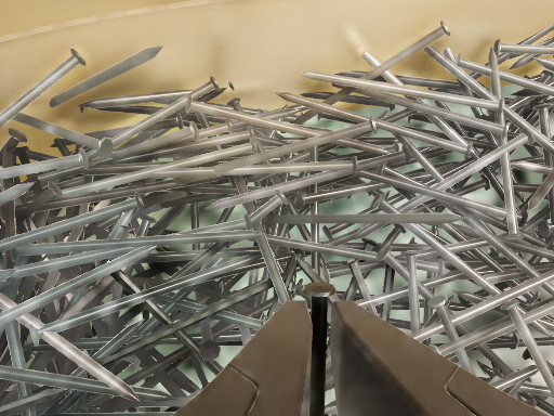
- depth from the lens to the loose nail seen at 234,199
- 18.3 cm
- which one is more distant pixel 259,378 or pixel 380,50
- pixel 380,50
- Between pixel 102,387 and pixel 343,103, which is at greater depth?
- pixel 343,103
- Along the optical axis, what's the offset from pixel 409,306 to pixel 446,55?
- 3.0 cm
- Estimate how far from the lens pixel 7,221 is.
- 16.3 cm
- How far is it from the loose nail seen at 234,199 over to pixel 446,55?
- 10.0 cm
